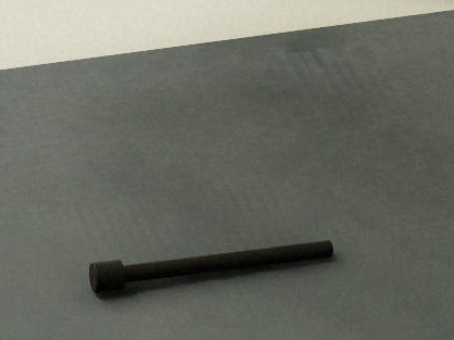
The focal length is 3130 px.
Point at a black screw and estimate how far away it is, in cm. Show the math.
Location: (104, 275)
Edges: (89, 278), (333, 248)
Span in the image = sqrt((333 - 89)^2 + (278 - 248)^2) = 246 px
Actual span ≈ 4.2 cm
Depth = focal length * actual span / span in the image = 3130 * 4.2 / 246 = 53.4 cm
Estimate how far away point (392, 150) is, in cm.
55.6
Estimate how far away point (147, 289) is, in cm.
51.7
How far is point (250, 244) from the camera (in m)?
0.529
